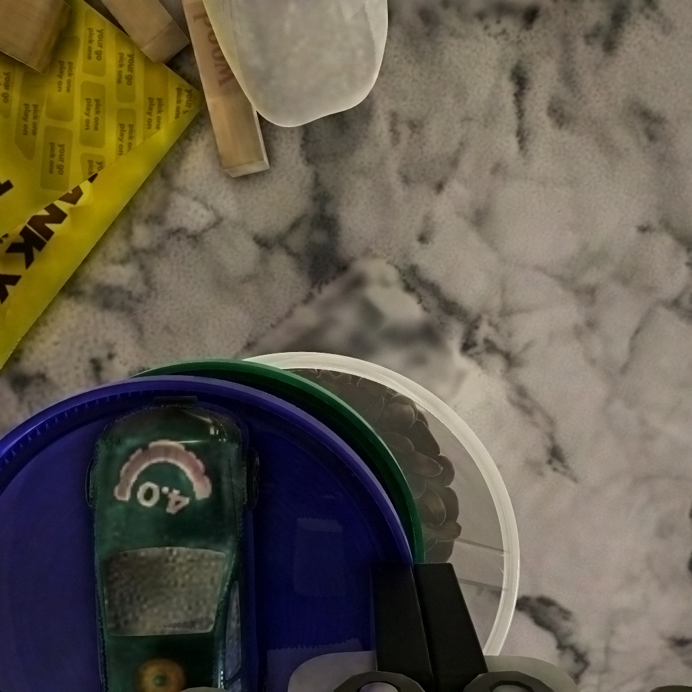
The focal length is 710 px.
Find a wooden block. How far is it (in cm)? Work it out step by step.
Location: (169, 37)
Edge pixels: (129, 35), (163, 7)
Span in the image = √((163 - 129)² + (35 - 7)²) = 44 px
Real span ≈ 1.4 cm
Distance from the camera = focal length · real span / span in the image = 710 · 1.4 / 44 = 22.6 cm
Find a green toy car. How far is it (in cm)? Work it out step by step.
Location: (170, 469)
Edge pixels: (92, 548), (253, 542)
Span in the image = √((253 - 92)² + (548 - 542)²) = 161 px
Real span ≈ 2.6 cm
Distance from the camera = focal length · real span / span in the image = 710 · 2.6 / 161 = 11.5 cm
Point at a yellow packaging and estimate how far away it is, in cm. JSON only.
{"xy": [26, 261], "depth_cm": 26.3}
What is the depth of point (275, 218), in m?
0.266
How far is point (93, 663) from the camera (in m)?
0.129
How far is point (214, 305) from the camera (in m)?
0.270
